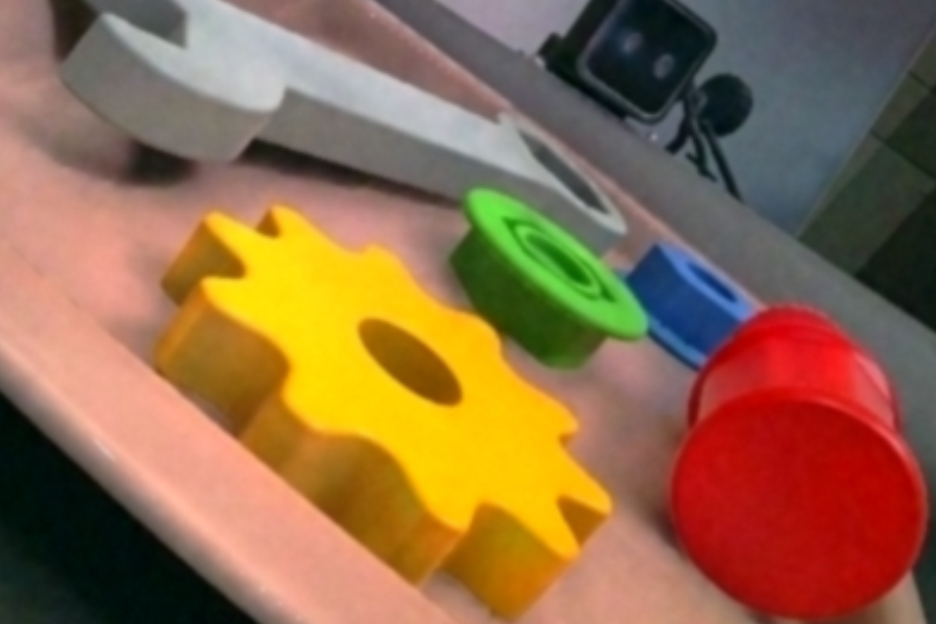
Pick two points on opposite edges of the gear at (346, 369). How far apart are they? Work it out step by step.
True size ~ 5.1 cm
Edge pixels: (189, 238), (574, 559)
Apparent size = sqrt((574 - 189)**2 + (559 - 238)**2) = 501 px
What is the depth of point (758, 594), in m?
0.155
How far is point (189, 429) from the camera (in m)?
0.092
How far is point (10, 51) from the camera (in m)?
0.156
